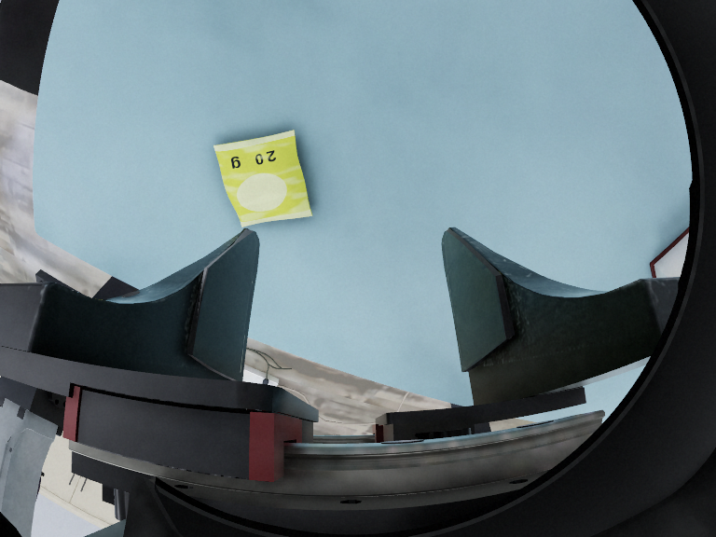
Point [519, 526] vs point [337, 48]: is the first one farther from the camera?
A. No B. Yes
A
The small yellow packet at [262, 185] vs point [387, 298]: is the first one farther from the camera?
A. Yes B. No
B
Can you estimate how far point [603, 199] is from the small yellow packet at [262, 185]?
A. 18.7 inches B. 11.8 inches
B
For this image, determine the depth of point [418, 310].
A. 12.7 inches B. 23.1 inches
A
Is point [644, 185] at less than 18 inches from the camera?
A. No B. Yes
B
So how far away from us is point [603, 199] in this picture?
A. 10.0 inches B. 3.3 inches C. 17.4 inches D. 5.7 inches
A
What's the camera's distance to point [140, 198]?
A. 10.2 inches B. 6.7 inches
A
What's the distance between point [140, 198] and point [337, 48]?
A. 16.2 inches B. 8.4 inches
B
